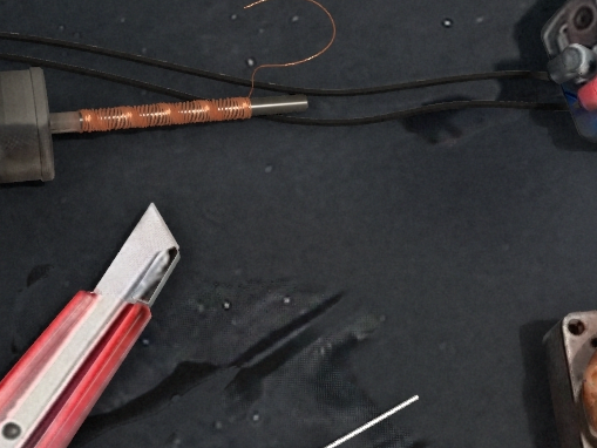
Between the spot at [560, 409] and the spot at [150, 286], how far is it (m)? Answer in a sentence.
That's roughly 0.159 metres.
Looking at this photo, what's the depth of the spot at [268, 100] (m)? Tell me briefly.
Looks like 0.412 metres.
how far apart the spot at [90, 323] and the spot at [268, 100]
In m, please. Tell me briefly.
approx 0.116 metres
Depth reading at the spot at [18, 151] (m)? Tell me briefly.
0.370 metres.
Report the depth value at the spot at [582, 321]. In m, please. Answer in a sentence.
Its depth is about 0.361 metres.
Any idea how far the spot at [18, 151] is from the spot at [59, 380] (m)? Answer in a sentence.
I'd say 0.086 metres.
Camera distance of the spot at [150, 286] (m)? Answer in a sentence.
I'd estimate 0.378 metres.
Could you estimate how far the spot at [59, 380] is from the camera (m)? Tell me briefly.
Estimated at 0.364 metres.
